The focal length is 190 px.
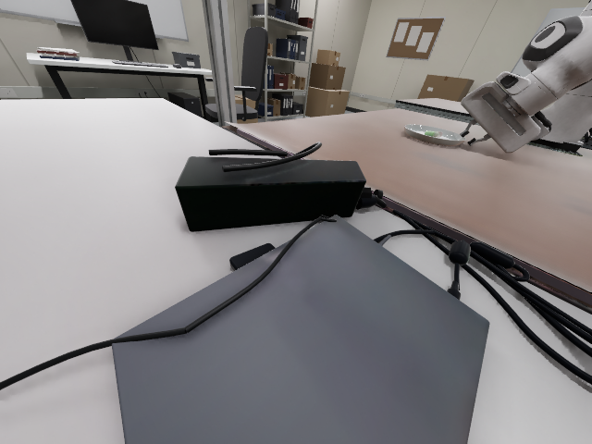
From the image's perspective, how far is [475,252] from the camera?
213 millimetres

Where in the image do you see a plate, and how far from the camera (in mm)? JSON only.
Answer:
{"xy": [413, 129], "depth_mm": 709}

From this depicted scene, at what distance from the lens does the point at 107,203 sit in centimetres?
22.5

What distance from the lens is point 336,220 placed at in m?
0.21

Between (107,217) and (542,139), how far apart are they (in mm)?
1277

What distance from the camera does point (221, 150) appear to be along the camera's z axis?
0.21 metres

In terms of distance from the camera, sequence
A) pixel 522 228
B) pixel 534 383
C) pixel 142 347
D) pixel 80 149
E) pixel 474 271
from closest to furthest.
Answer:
pixel 142 347 < pixel 534 383 < pixel 474 271 < pixel 522 228 < pixel 80 149

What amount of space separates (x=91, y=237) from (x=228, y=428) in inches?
8.20

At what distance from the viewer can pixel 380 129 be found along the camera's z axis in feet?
2.25

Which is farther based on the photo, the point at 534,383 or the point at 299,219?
the point at 299,219

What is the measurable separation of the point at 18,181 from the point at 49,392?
29.1cm

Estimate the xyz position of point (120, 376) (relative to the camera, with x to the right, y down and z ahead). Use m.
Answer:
(-0.086, 0.076, 0.095)

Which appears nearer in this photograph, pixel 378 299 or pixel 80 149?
pixel 378 299

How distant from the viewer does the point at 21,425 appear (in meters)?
0.09

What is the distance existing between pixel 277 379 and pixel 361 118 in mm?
924

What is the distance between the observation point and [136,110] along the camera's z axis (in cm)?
55.1

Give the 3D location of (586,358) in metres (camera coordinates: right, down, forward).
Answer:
(0.217, 0.102, 0.144)

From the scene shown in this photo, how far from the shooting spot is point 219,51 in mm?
453
